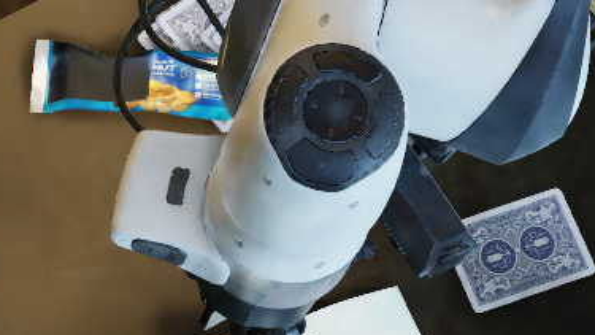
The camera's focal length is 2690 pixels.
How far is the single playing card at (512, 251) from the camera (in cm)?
183.5
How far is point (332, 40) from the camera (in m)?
1.303
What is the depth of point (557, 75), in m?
1.350
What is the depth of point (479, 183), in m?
1.776
